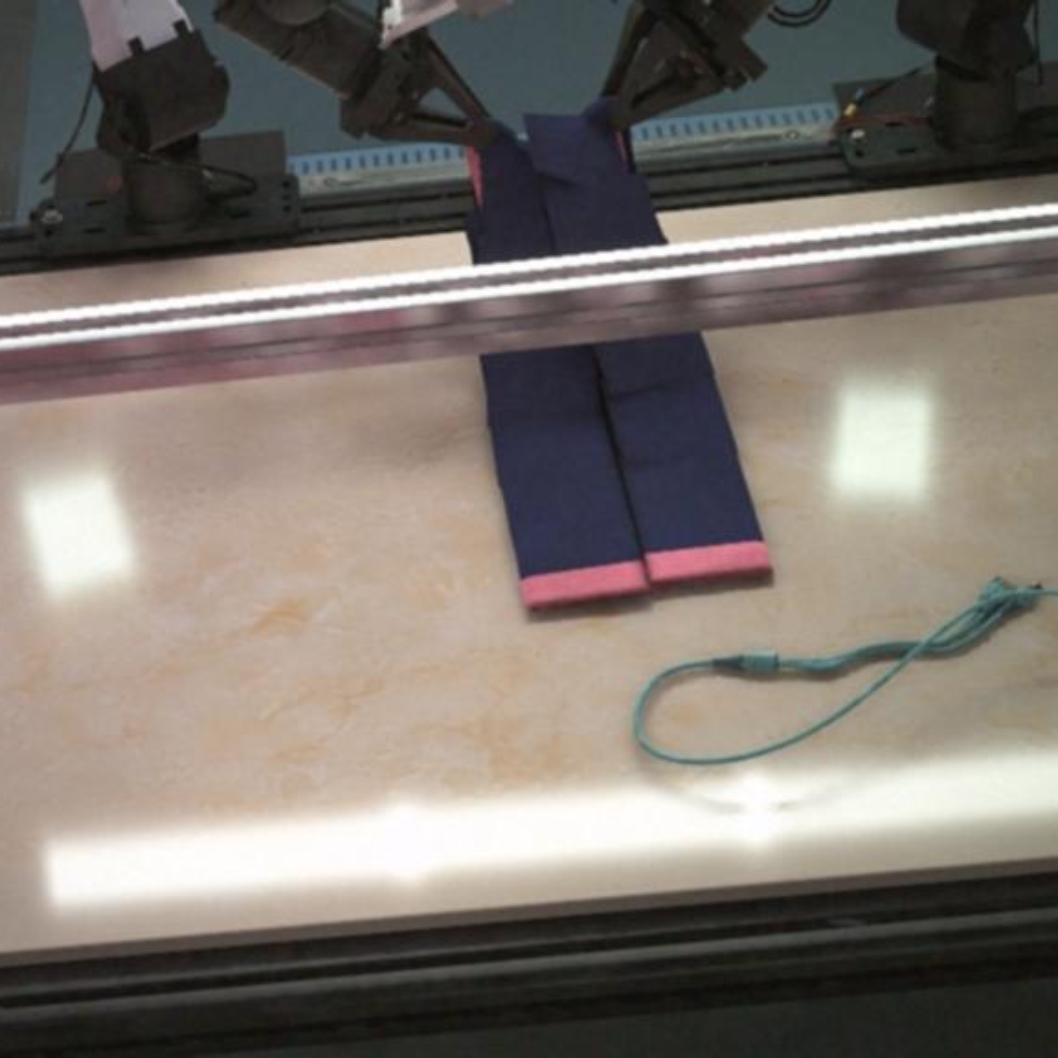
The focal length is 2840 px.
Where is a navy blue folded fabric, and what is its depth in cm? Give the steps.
Position in the image: (597, 427)
Edge pixels: (497, 485), (736, 447)
Apparent size = sqrt((736 - 497)^2 + (485 - 447)^2) = 242 px
True size ≈ 15.9 cm
Depth = focal length * true size / apparent size = 2840 * 15.9 / 242 = 186.6 cm
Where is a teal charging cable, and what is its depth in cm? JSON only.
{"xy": [750, 662], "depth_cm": 169.3}
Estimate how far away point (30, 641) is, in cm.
178.1
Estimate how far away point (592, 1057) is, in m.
2.466
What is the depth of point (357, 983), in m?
1.545
